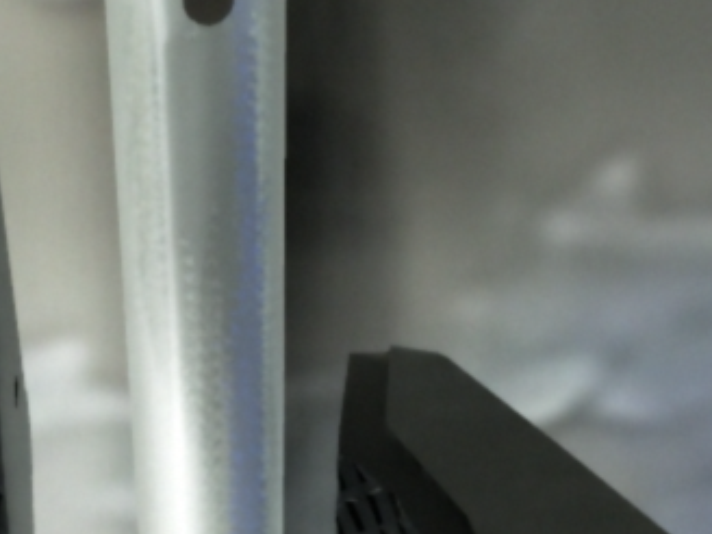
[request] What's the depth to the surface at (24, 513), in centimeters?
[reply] About 9.7 cm
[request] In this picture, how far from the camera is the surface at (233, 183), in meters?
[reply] About 0.100 m
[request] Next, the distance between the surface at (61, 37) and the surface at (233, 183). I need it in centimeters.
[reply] About 1.7 cm
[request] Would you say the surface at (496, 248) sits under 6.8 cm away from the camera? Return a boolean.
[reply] False
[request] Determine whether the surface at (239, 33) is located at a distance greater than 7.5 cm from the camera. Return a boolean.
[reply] True
